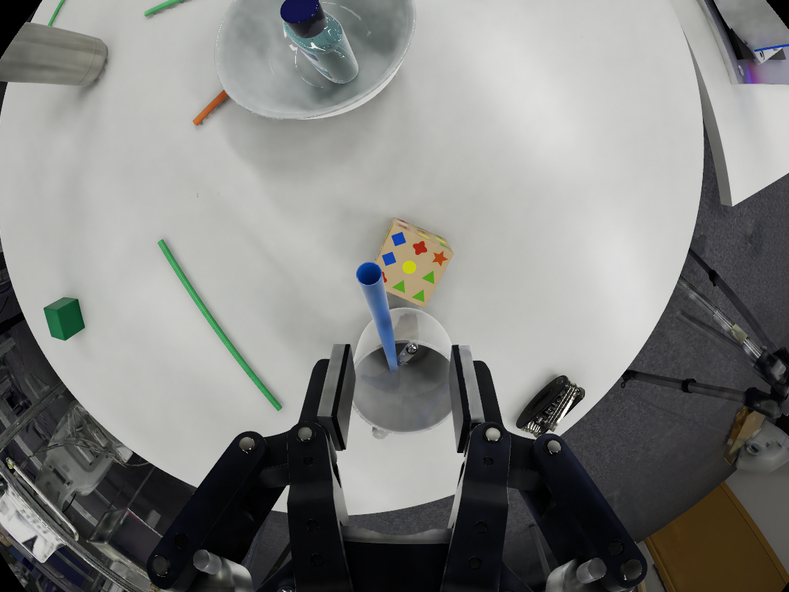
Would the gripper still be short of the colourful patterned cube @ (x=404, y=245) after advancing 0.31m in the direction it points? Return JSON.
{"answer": false}

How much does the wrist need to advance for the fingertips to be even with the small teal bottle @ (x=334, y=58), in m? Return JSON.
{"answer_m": 0.153}

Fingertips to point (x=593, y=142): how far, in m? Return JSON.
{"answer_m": 0.300}

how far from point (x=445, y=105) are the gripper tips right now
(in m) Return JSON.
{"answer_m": 0.242}

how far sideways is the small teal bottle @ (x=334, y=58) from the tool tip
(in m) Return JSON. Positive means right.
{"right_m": -0.048}

